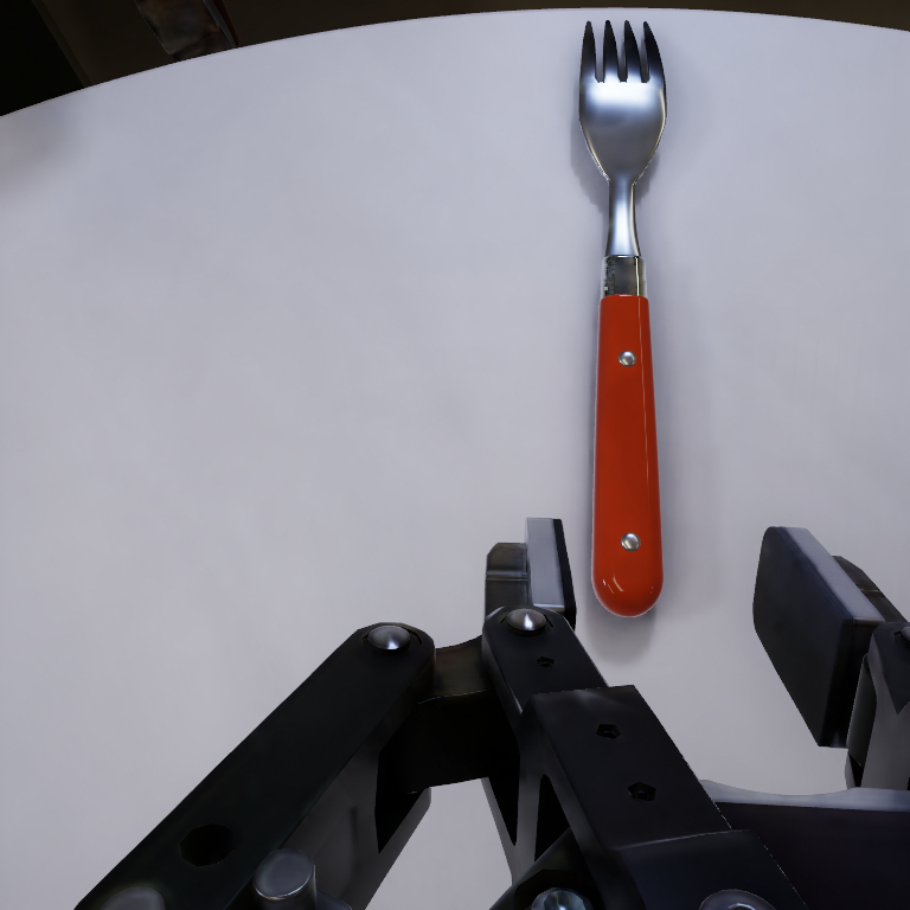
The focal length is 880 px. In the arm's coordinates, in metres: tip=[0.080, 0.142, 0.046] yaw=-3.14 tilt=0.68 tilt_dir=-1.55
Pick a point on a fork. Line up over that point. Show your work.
Fork: pixel (626, 366)
Where the gripper would land: (610, 618)
Error right in the image ≈ 0.003 m
Error up in the image ≈ 0.065 m
Image right, in the arm's axes = (cos(yaw), sin(yaw)) = (cos(-3.14), sin(-3.14)) = (-1.000, -0.002)
Image up, in the arm's axes = (-sin(yaw), cos(yaw)) = (0.002, -1.000)
Move = error right × image right + error up × image up = 0.003 × (-1.000, -0.002) + 0.065 × (0.002, -1.000) = (-0.003, -0.065) m
Target = tip + move = (0.080, 0.142) + (-0.003, -0.065) = (0.077, 0.077) m
Distance to move = √((-0.003)² + (-0.065)²) = 0.065 m
Lined up before moving (within 0.02 m)? 0.065 ≥ 0.02, so no
